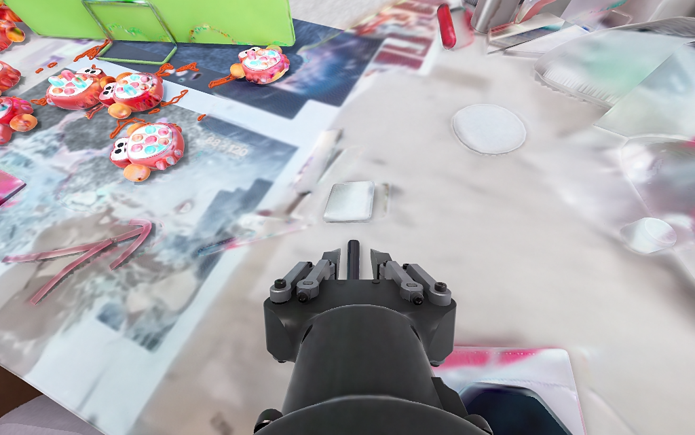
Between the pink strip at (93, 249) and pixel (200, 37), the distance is 46.3 cm.
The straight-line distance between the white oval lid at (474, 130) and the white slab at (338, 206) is 27.3 cm.
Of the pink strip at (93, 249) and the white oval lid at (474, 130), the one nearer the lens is the pink strip.
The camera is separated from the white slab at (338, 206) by 32.6 cm.
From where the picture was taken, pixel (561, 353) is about 24.8 cm away.
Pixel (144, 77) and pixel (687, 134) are 87.9 cm apart.
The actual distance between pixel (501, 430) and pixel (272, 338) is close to 22.4 cm.
